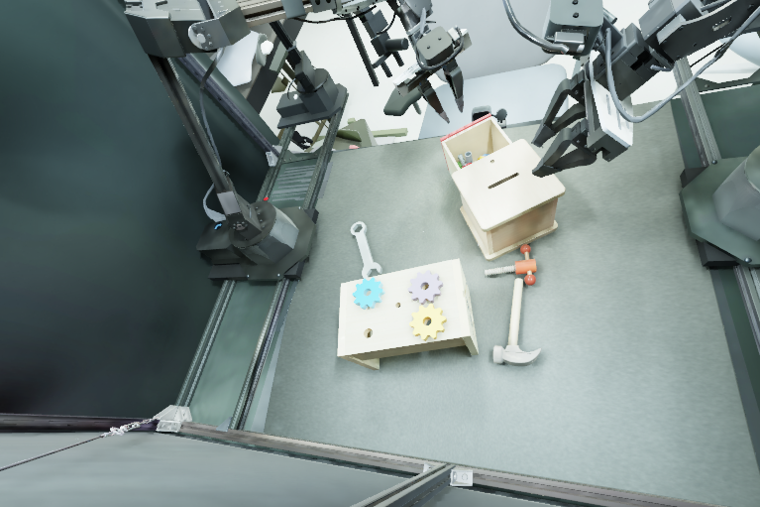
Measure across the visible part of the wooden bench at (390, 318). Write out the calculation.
Real size ≈ 21.1 cm
Edge pixels: (339, 326), (471, 306)
Apparent size = √((471 - 339)² + (326 - 306)²) = 134 px
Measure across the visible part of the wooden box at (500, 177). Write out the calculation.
Real size ≈ 27.6 cm
Edge pixels: (472, 122), (533, 241)
Apparent size = √((533 - 472)² + (241 - 122)²) = 134 px
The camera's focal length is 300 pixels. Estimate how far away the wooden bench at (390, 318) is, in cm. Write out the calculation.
Distance = focal length · real size / apparent size = 300 · 21.1 / 134 = 47.2 cm
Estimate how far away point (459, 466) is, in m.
0.45
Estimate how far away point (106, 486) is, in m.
0.27
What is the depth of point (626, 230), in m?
0.54
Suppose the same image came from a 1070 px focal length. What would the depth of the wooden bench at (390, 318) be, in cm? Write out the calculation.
Distance = focal length · real size / apparent size = 1070 · 21.1 / 134 = 168.5 cm
